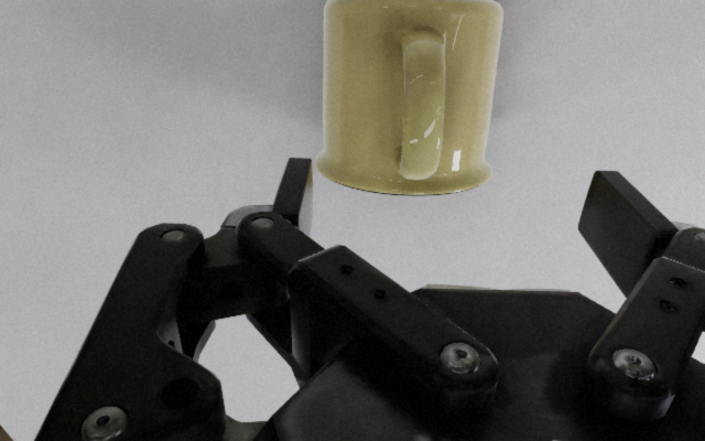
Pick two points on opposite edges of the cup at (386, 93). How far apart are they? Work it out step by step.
Actual span ≈ 8.2 cm
Opposite edges: (322, 90), (492, 100)
Span in the image = sqrt((492 - 322)^2 + (100 - 90)^2) = 170 px
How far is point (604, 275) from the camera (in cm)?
36.2
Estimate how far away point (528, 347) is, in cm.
8.5
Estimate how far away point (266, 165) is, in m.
0.336
